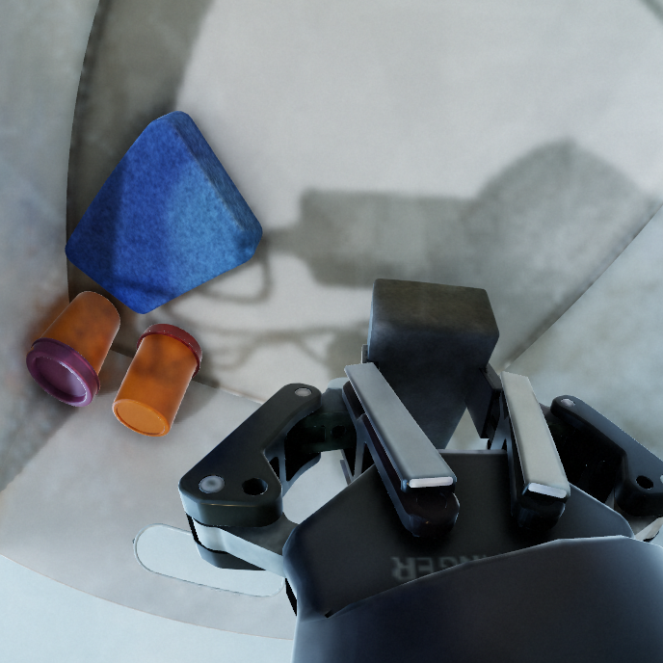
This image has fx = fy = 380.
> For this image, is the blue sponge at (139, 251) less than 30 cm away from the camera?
yes
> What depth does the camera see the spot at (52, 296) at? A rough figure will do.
18 cm
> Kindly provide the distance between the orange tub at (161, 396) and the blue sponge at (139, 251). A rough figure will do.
8 cm
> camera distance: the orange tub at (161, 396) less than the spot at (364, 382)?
no
